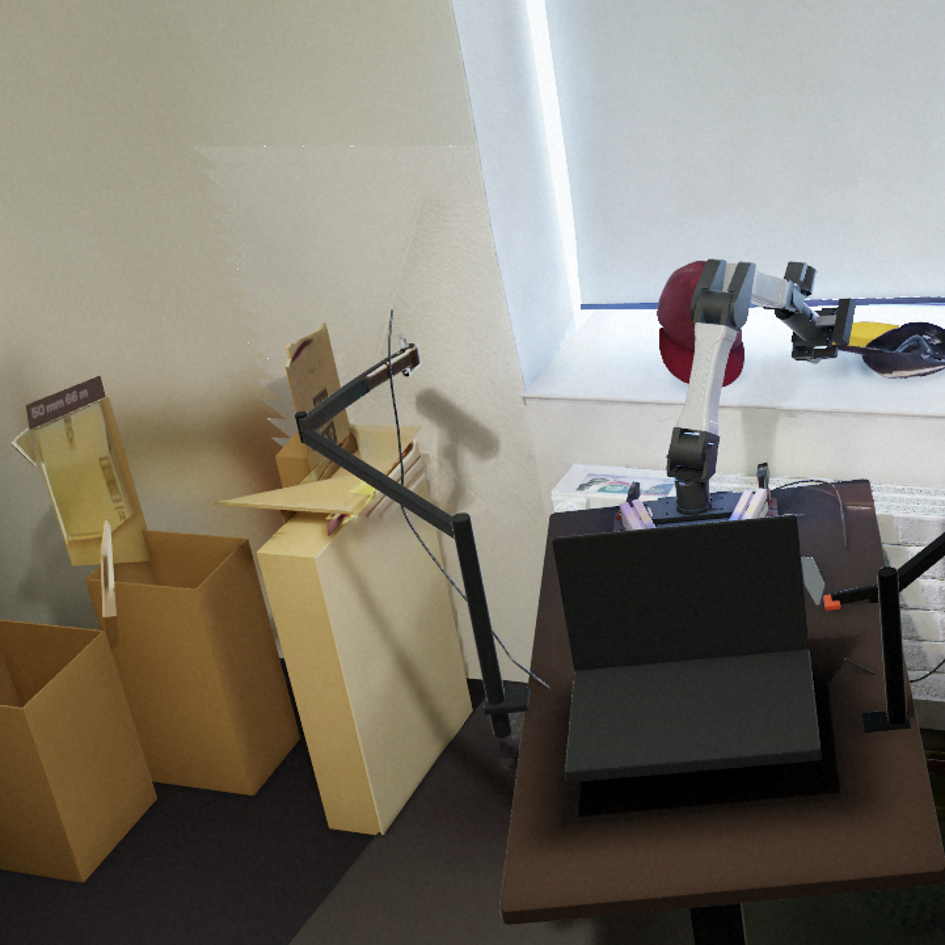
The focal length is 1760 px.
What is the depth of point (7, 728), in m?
3.535
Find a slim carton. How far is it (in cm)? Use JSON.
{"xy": [357, 621], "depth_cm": 355.5}
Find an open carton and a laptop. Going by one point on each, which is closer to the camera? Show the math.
Open carton: pixel (140, 593), depth: about 370.6 cm
Laptop: pixel (673, 621), depth: about 263.7 cm
Depths: 263.7 < 370.6
Closer: laptop
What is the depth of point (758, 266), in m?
3.853
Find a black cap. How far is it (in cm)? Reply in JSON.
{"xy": [893, 358], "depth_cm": 358.8}
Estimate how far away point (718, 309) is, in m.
3.163
